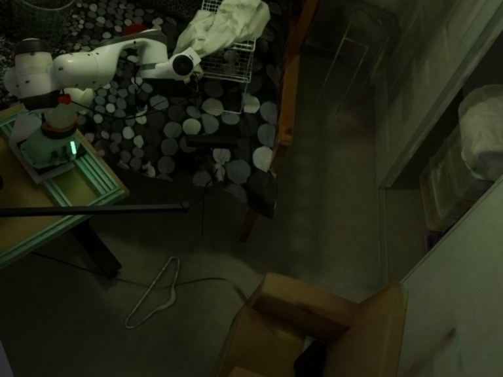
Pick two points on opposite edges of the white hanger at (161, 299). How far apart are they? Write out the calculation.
True size ~ 13.8 cm
Opposite edges: (148, 289), (170, 305)
Size in the image = sqrt((170 - 148)**2 + (305 - 289)**2) = 27 px
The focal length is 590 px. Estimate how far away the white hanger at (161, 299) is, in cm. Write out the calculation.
Distance from the camera = focal length * true size / size in the image = 590 * 13.8 / 27 = 301.6 cm
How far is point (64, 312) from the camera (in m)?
2.839
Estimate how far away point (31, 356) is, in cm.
269.6
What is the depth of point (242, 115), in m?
2.735
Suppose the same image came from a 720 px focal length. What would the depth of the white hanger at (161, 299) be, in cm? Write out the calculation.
Distance from the camera = focal length * true size / size in the image = 720 * 13.8 / 27 = 368.0 cm
